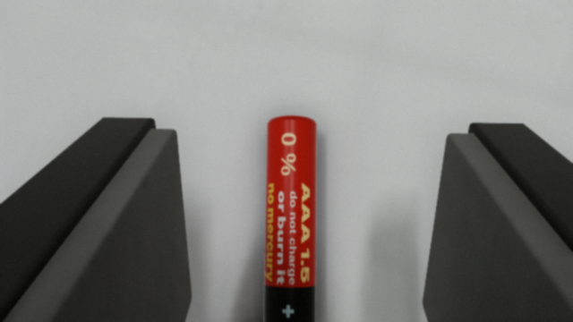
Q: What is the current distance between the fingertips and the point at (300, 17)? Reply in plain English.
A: About 0.060m from the point at (300, 17).
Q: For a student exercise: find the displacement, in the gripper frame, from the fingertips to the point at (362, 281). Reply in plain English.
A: 0.012m to the right, 0.031m down and 0.027m forward to get there.
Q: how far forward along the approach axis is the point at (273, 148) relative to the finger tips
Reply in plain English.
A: 0.033m in the pointing direction.
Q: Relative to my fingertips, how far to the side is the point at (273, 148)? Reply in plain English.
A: Should be 0.007m to the left.
